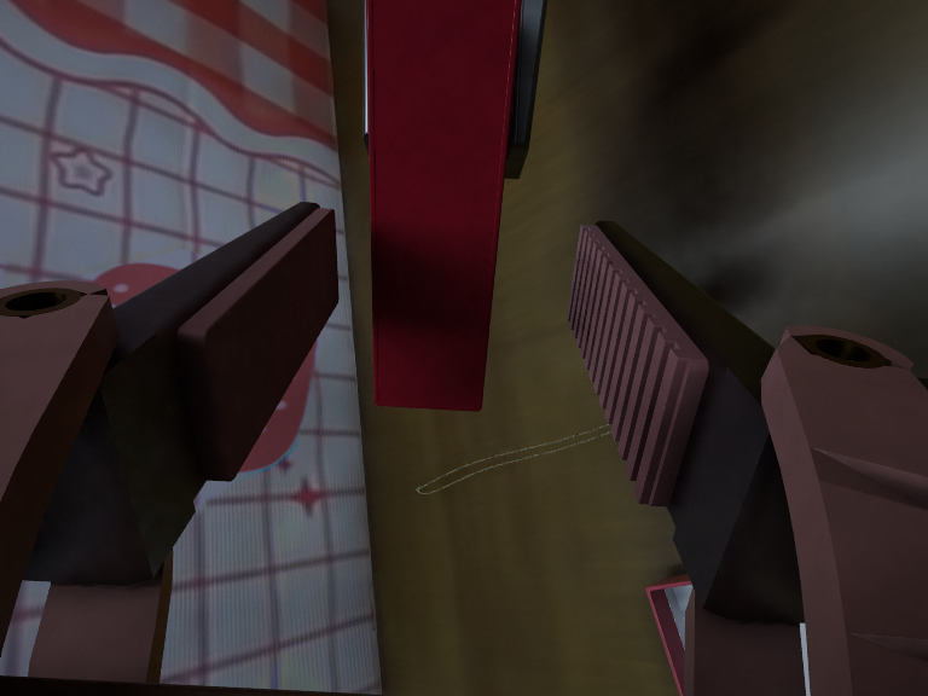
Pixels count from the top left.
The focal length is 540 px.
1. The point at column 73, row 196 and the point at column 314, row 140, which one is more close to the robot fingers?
point at column 73, row 196
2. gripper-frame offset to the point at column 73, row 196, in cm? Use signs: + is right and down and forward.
[-21.4, 2.5, 19.3]
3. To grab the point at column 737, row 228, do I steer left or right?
right
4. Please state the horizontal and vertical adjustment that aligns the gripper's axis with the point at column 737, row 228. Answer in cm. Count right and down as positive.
[11.4, 2.4]
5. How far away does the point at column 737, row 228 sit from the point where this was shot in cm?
22.7
